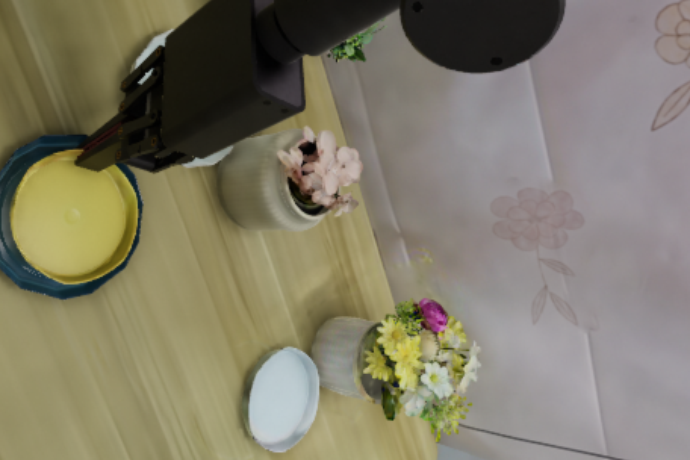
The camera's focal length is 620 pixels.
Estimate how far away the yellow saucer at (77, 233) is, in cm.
51.3
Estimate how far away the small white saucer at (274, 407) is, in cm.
65.0
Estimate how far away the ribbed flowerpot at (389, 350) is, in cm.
69.5
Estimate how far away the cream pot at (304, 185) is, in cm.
64.1
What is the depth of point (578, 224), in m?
0.669
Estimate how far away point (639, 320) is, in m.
0.670
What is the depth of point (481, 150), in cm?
70.6
